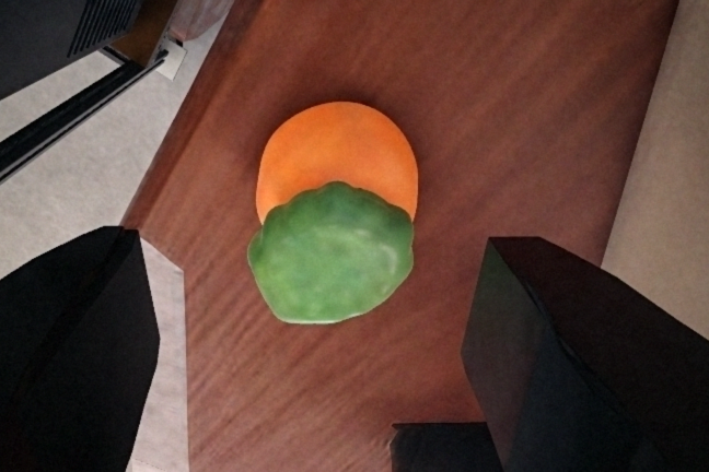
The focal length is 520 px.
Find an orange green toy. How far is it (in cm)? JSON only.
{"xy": [363, 219], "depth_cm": 9.1}
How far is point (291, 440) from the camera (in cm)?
18.9
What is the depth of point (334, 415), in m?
0.180
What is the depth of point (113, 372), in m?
0.062
